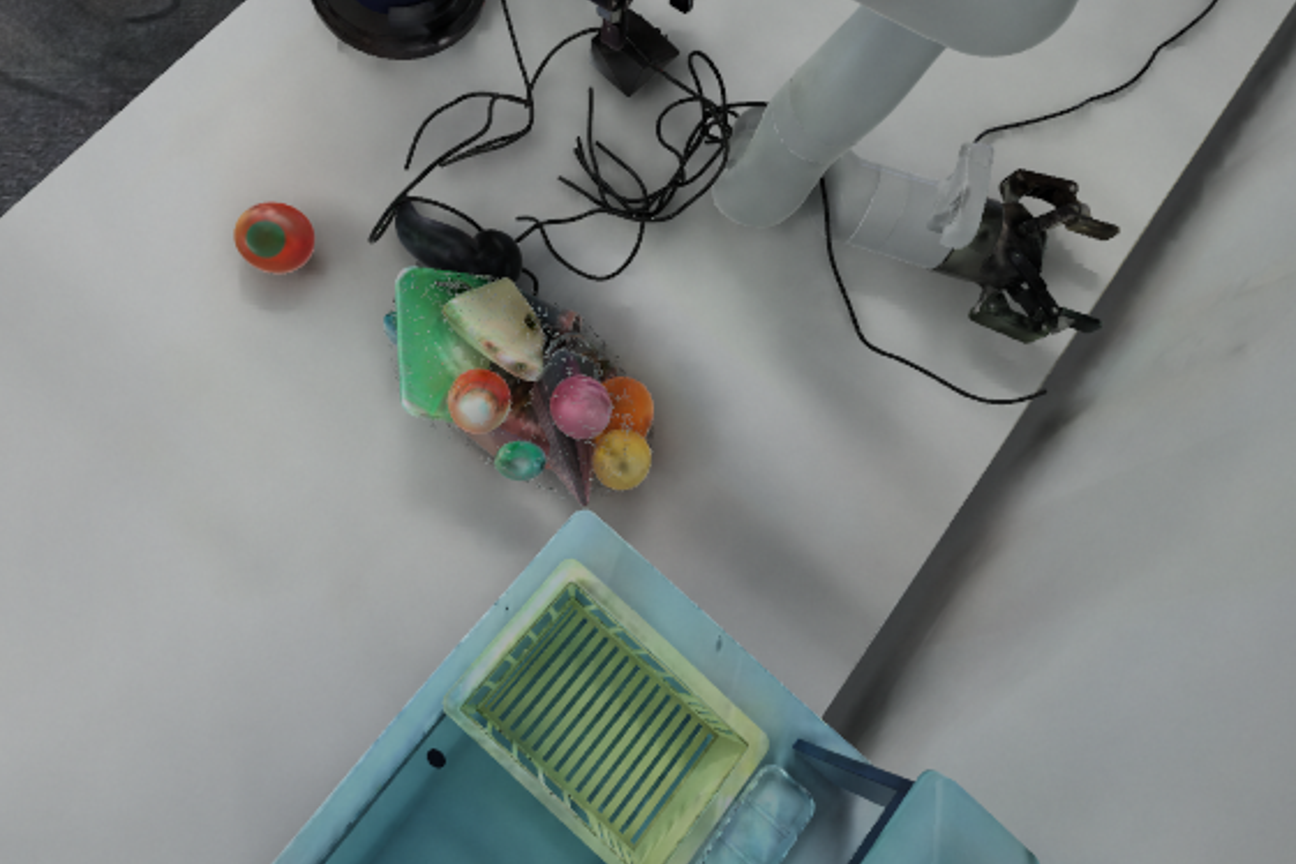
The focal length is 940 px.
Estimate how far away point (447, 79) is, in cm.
83.7
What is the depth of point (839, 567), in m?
0.768
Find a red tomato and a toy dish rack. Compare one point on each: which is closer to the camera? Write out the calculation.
Red tomato: pixel (280, 234), depth ≈ 73.8 cm
Toy dish rack: pixel (696, 779), depth ≈ 65.3 cm
Depths: 65.3 < 73.8
Answer: toy dish rack
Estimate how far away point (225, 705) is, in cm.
69.1
